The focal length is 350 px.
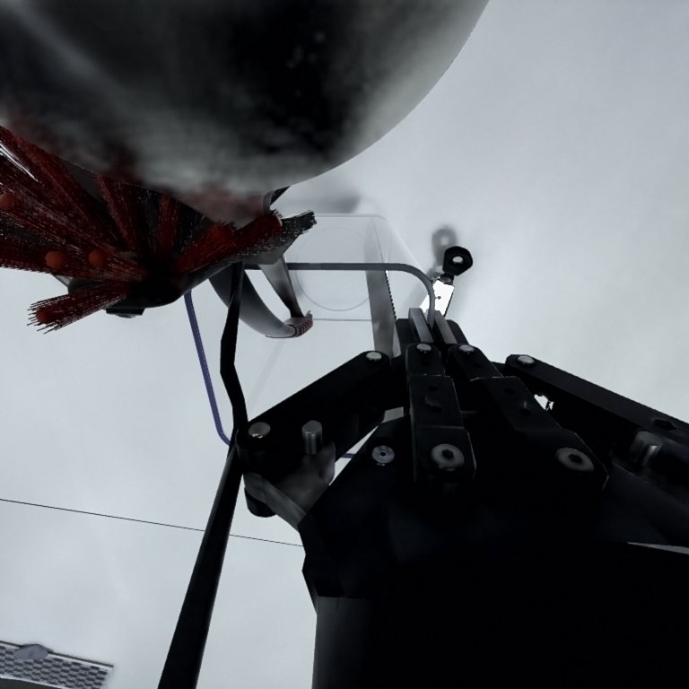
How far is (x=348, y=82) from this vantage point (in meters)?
0.037

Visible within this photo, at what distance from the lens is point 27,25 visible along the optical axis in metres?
0.028

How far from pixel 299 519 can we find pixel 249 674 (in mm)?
1052

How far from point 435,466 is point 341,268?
8.9 cm

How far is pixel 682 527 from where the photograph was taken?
2.65 inches

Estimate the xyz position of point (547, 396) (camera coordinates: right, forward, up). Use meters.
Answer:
(0.063, 0.108, -0.016)

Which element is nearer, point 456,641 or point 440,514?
point 456,641

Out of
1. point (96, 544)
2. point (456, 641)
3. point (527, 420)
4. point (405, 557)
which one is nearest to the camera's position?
point (456, 641)

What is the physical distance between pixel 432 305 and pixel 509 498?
8.5cm

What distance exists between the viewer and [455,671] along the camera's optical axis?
0.035 metres

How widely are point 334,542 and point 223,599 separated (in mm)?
756

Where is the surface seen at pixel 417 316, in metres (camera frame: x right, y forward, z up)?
(0.032, 0.153, 0.012)

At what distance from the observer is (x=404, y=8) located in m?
0.033

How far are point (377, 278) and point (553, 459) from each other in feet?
0.607

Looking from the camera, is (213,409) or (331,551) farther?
(213,409)

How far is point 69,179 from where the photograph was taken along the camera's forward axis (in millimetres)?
73

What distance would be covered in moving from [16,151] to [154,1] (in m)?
0.070

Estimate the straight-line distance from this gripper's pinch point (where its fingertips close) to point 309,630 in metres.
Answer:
0.786

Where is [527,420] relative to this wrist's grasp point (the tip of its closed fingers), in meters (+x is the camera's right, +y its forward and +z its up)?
(0.007, -0.084, -0.026)

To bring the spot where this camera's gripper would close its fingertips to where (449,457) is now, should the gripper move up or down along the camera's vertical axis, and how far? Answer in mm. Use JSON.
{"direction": "down", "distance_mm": 30}

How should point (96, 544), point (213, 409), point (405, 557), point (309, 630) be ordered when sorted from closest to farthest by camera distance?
point (405, 557), point (213, 409), point (96, 544), point (309, 630)

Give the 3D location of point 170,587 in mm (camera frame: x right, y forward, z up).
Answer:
(-312, 625, -437)

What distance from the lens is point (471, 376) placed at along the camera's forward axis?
109 millimetres

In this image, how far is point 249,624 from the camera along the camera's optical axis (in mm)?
688

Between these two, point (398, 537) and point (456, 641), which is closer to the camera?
point (456, 641)

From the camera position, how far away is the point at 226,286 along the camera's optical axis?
5.51 inches

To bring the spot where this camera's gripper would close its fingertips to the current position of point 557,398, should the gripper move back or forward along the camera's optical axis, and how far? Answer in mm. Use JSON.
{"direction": "back", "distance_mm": 63}
